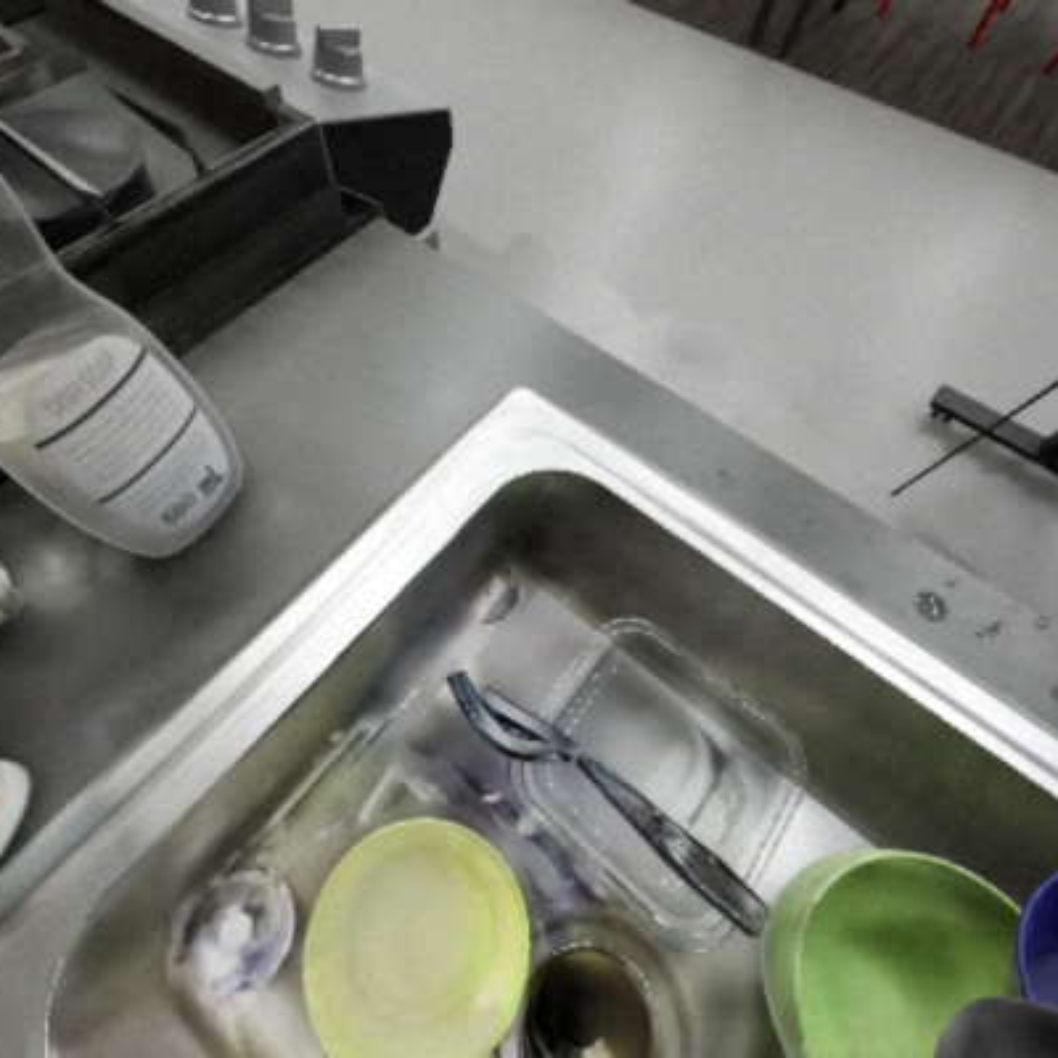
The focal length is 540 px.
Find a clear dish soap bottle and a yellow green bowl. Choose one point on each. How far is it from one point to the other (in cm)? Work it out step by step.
Clear dish soap bottle: at (75, 368), depth ≈ 20.0 cm
Yellow green bowl: at (453, 919), depth ≈ 33.7 cm
Gap in the image plane ≈ 33.1 cm
Depth gap = 33.7 - 20.0 = 13.7 cm
Distance = √(gap in the image plane² + depth gap²) = √(33.1² + 13.7²) = 35.8 cm
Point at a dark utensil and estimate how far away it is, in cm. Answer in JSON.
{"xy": [723, 900], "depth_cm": 28.7}
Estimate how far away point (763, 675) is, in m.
0.371
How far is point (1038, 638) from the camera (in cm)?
29.5
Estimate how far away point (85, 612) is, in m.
0.292
